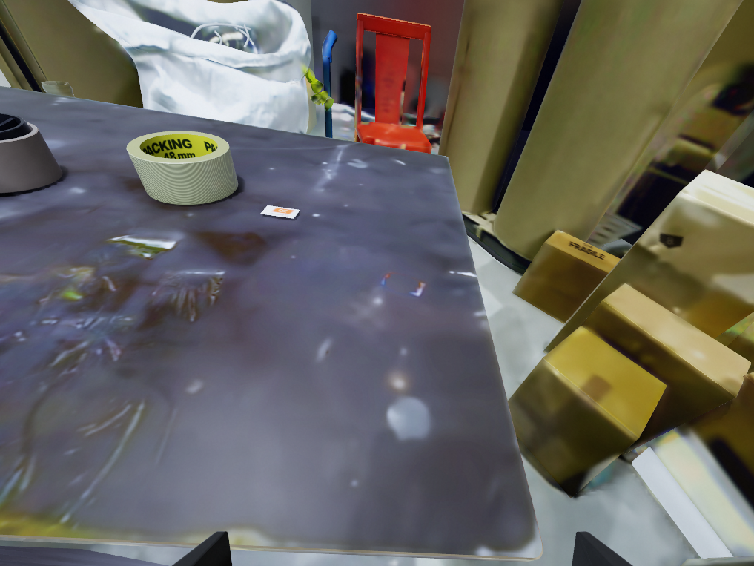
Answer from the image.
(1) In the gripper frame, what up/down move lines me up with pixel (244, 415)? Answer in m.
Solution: Down 0.024 m.
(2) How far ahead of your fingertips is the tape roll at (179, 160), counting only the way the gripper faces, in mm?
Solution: 271 mm.
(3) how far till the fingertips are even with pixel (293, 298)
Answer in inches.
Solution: 7.6 in.
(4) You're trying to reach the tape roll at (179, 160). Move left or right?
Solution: Left.
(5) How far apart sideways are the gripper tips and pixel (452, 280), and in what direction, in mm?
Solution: Right 56 mm.
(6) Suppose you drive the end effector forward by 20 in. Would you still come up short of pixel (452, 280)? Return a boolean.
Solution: False
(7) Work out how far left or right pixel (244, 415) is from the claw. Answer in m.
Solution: Left 0.101 m.
